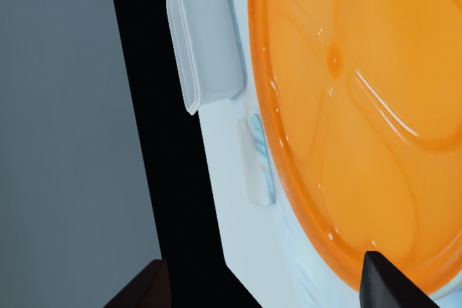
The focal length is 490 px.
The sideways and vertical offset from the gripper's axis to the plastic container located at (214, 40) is 4.2 centimeters to the left and 4.1 centimeters down.
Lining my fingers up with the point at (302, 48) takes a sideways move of 1.8 centimeters to the right.
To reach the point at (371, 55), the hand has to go right.
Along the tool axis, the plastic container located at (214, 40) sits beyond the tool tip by 30.3 centimeters.
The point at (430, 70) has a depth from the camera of 15.2 centimeters.
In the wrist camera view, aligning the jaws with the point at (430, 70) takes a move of 5.1 centimeters to the right and 2.6 centimeters up.
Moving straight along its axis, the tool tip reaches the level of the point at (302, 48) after 15.4 centimeters.
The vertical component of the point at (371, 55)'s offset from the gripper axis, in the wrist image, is 2.0 centimeters up.
